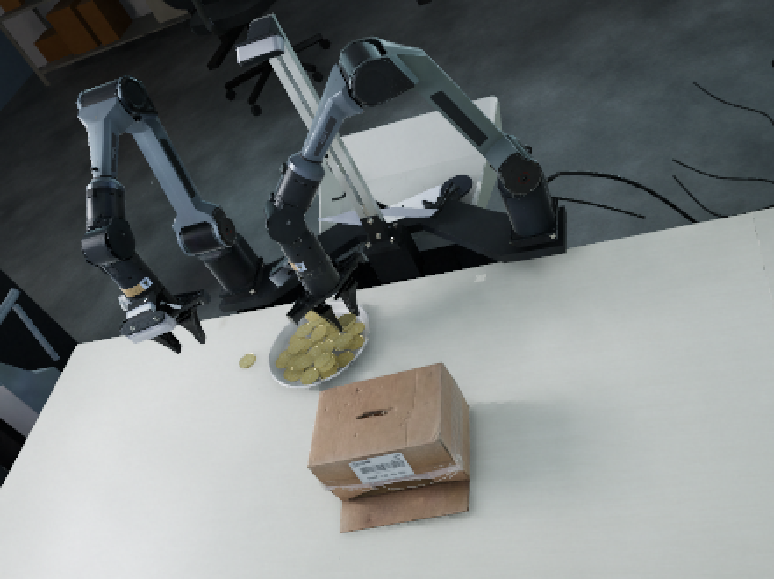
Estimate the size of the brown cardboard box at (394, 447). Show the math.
Physical size ≈ 23.2 cm
Endpoints: (307, 462), (470, 434)
Size in pixels = sqrt((470 - 307)^2 + (462 - 434)^2) = 165 px
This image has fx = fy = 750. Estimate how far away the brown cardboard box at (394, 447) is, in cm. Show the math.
Distance from the camera = focal length * physical size / size in pixels = 750 * 23.2 / 165 = 105.5 cm
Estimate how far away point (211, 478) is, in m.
1.233
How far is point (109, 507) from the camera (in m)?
1.277
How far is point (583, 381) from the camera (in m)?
1.075
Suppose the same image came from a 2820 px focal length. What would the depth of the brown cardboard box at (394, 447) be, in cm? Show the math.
Distance from the camera = focal length * physical size / size in pixels = 2820 * 23.2 / 165 = 396.5 cm
